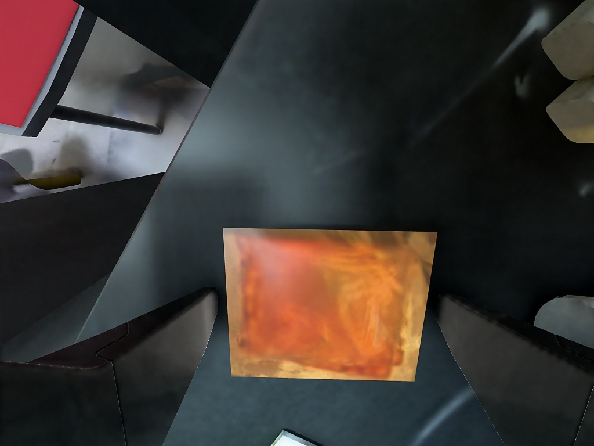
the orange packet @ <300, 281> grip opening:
73 millimetres
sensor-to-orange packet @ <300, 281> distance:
99 millimetres
